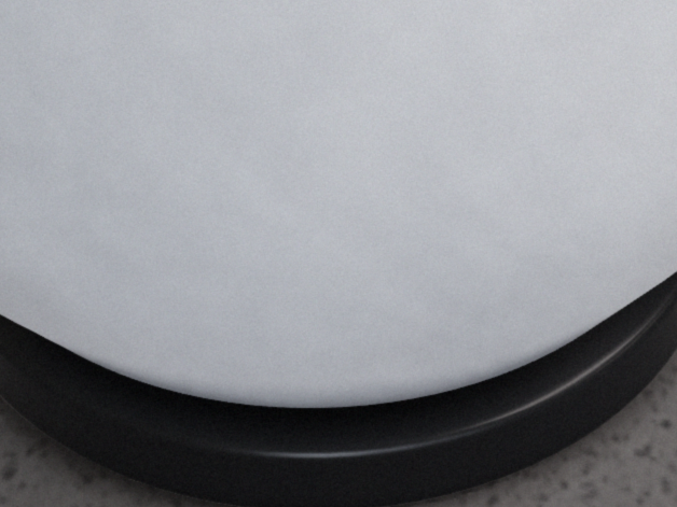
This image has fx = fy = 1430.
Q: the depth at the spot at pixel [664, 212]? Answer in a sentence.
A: Seen from the camera, the spot at pixel [664, 212] lies at a depth of 187 mm.
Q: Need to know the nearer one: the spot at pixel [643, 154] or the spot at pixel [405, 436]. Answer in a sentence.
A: Between the spot at pixel [643, 154] and the spot at pixel [405, 436], the one that comes first in depth is the spot at pixel [643, 154].
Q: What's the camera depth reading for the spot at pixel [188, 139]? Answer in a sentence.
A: The distance from the camera to the spot at pixel [188, 139] is 161 mm.
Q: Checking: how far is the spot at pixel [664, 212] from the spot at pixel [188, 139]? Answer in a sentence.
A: Between the spot at pixel [664, 212] and the spot at pixel [188, 139], the distance is 66 mm.
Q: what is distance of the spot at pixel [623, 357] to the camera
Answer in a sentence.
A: The spot at pixel [623, 357] has a depth from the camera of 233 mm.
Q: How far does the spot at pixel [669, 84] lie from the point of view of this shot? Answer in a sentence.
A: From where the picture was taken, the spot at pixel [669, 84] is about 169 mm away.
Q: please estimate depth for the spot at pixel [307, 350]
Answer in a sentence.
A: The camera sees the spot at pixel [307, 350] at a depth of 189 mm.
